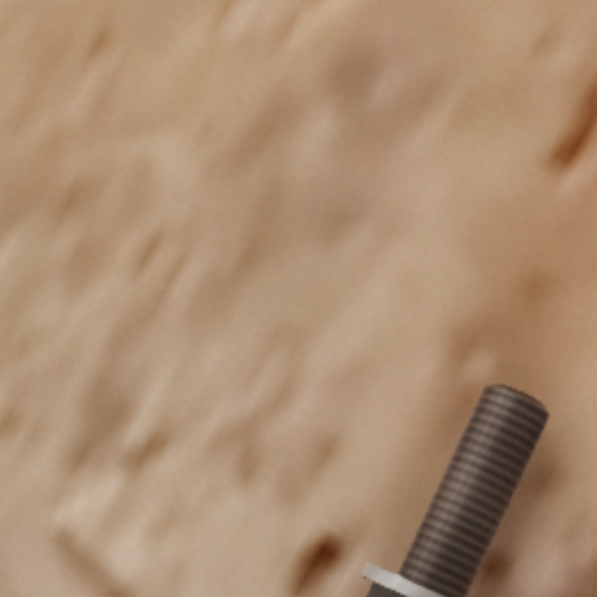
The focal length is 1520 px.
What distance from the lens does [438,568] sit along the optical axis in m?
0.138

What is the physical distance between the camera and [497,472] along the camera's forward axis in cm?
14.0

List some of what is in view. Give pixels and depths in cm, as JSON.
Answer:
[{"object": "flanged bolt", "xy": [511, 417], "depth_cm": 14.1}]

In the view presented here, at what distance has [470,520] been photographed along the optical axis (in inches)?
5.48

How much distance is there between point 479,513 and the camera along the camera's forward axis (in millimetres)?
139
